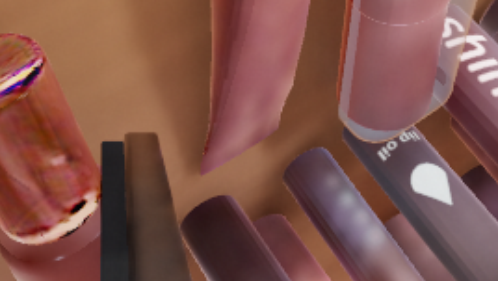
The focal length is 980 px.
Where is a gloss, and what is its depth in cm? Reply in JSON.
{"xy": [339, 196], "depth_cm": 25.9}
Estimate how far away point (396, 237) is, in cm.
33.0
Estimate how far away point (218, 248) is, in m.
0.252
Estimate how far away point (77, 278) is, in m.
0.131
